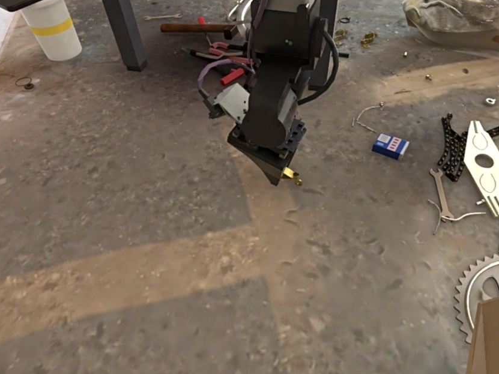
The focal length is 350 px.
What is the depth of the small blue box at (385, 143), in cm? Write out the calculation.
Real size ≈ 5.7 cm
Endpoints: (375, 140), (405, 151)
Size in pixels = √((405 - 375)² + (151 - 140)²) = 32 px
Depth = focal length × real size / size in pixels = 350 × 5.7 / 32 = 62.3 cm
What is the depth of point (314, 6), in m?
0.38
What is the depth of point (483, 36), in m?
0.86
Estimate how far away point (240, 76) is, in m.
0.86
